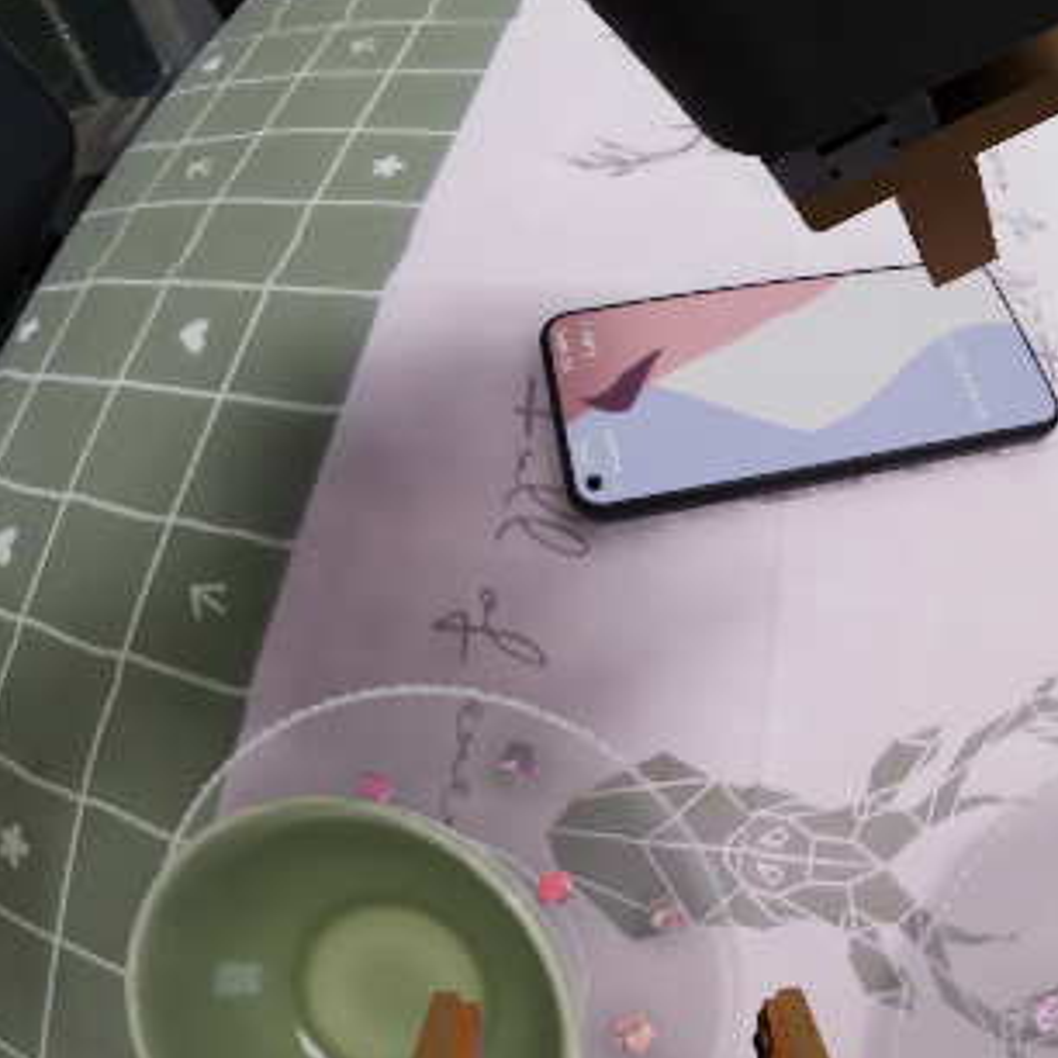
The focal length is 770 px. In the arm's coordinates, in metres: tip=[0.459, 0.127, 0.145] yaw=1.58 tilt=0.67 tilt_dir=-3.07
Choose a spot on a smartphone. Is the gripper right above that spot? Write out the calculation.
Smartphone: at (807, 402)
Going straight down, the gripper lands at: (622, 971)
Gap right in the picture ≈ 0.055 m
Gap up in the picture ≈ 0.148 m
Picture right, in the arm's axes = (cos(yaw), sin(yaw)) = (cos(1.58), sin(1.58)) = (-0.009, 1.000)
Picture up, in the arm's axes = (-sin(yaw), cos(yaw)) = (-1.000, -0.009)
Move = gap right · picture right + gap up · picture up = 0.055 · (-0.009, 1.000) + 0.148 · (-1.000, -0.009) = (-0.148, 0.054) m
Target = tip + move = (0.459, 0.127) + (-0.148, 0.054) = (0.311, 0.181) m
Distance to move = √((-0.148)² + 0.054²) = 0.158 m
Lined up (within 0.02 m)? 0.158 ≥ 0.02, so no
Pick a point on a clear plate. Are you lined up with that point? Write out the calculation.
Clear plate: at (1056, 1007)
Going straight down, the gripper lands at: (622, 971)
Gap right in the picture ≈ 0.111 m
Gap up in the picture ≈ -0.025 m
Picture right, in the arm's axes = (cos(yaw), sin(yaw)) = (cos(1.58), sin(1.58)) = (-0.009, 1.000)
Picture up, in the arm's axes = (-sin(yaw), cos(yaw)) = (-1.000, -0.009)
Move = gap right · picture right + gap up · picture up = 0.111 · (-0.009, 1.000) + (-0.025) · (-1.000, -0.009) = (0.024, 0.111) m
Target = tip + move = (0.459, 0.127) + (0.024, 0.111) = (0.483, 0.238) m
Distance to move = √(0.024² + 0.111²) = 0.114 m
Lined up (within 0.02 m)? 0.114 ≥ 0.02, so no
